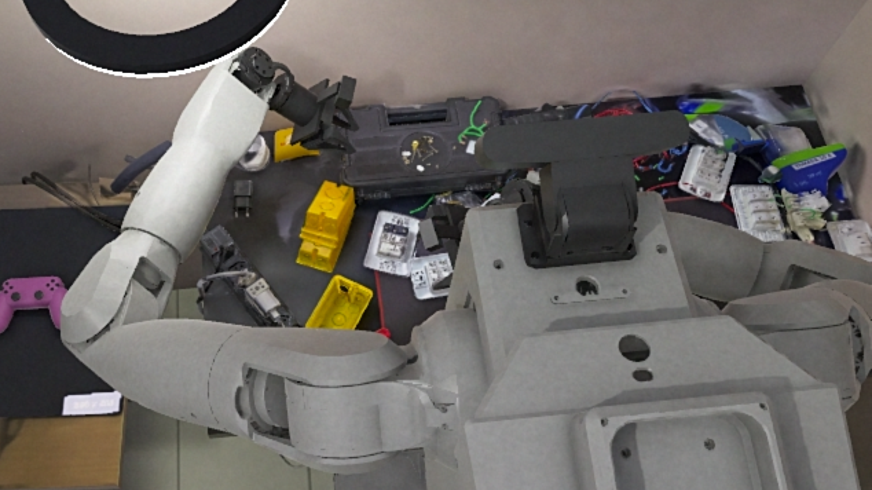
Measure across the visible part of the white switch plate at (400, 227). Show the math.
Real span ≈ 8.7 cm
Opposite edges: (369, 237), (416, 249)
Apparent span = sqrt((416 - 369)^2 + (249 - 237)^2) = 49 px
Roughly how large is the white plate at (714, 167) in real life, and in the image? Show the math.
Real span ≈ 9.7 cm
Opposite edges: (699, 198), (713, 148)
Apparent span = sqrt((713 - 699)^2 + (198 - 148)^2) = 52 px
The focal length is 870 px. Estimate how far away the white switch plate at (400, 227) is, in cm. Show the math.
Distance from the camera = focal length * real span / apparent span = 870 * 8.7 / 49 = 154.5 cm
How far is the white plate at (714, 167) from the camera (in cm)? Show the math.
Distance from the camera = focal length * real span / apparent span = 870 * 9.7 / 52 = 162.3 cm
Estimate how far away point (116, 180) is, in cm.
161.7
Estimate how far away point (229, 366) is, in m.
0.88
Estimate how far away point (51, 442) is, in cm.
144.5
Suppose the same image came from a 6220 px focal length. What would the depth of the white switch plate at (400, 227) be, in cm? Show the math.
Distance from the camera = focal length * real span / apparent span = 6220 * 8.7 / 49 = 1104.4 cm
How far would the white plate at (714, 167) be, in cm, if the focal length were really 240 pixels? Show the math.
Distance from the camera = focal length * real span / apparent span = 240 * 9.7 / 52 = 44.8 cm
